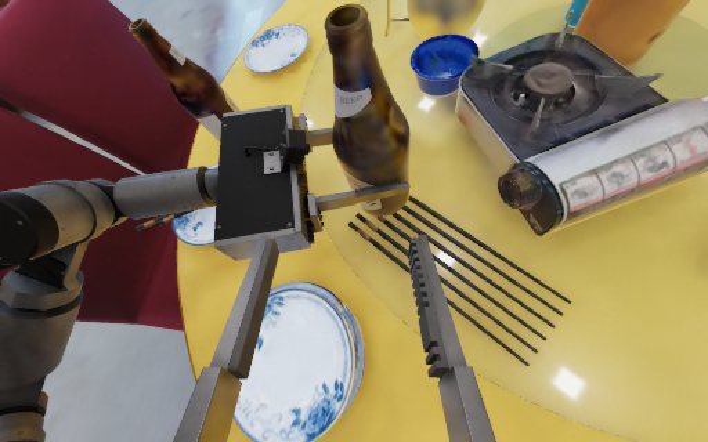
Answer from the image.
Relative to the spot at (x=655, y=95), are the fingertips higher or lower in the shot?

lower

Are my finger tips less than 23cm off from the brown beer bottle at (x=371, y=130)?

yes

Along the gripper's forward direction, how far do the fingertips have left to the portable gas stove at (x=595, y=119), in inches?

8.1

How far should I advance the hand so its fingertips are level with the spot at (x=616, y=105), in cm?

21.7

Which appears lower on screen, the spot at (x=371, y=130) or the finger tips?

the finger tips

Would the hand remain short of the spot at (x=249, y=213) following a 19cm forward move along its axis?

no

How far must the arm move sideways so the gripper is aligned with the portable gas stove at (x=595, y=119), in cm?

right 27.4

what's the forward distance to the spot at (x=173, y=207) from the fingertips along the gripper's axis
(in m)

0.114

